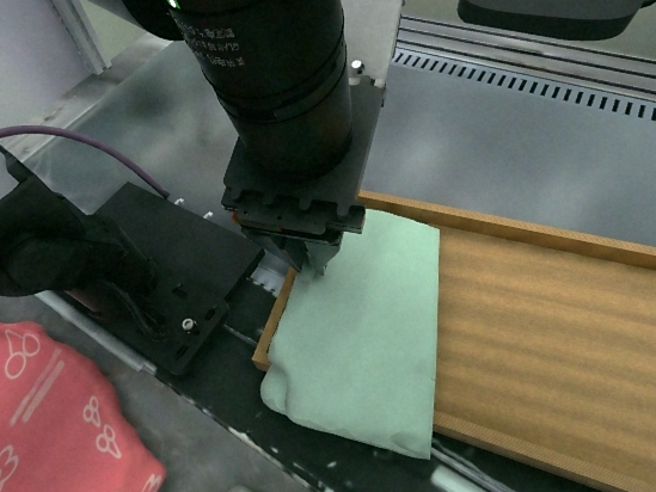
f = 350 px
[request] Looking from the camera, how much further away is the wooden tray wall seen at (x=643, y=256) than the light green folded cloth seen at (x=345, y=333) in m? Answer in JSON.
[reply] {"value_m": 0.062}
[request] If I'm looking through this camera, how far away is pixel (x=537, y=296) in m? Answer in JSON.
[reply] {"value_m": 0.297}
[request] How do pixel (x=382, y=74) and pixel (x=504, y=74) compare, which is closer to the camera? Answer in JSON.
[reply] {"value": "pixel (x=382, y=74)"}
[request] Depth reading at pixel (x=650, y=404) in m? Answer in JSON.
[reply] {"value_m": 0.254}
[request] Please tell me the depth of pixel (x=452, y=280) as seen from the camera. Report lengths in m. Answer in JSON.
[reply] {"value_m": 0.304}
[request] Measure the straight-line distance from pixel (x=532, y=213) to the light green folded cloth seen at (x=345, y=333). Report lengths in m. Answer in JSON.
[reply] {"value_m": 0.225}
[request] Looking at this photo, would you say pixel (x=532, y=213) is nearer to the camera than pixel (x=551, y=346)? Answer in JSON.
[reply] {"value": false}
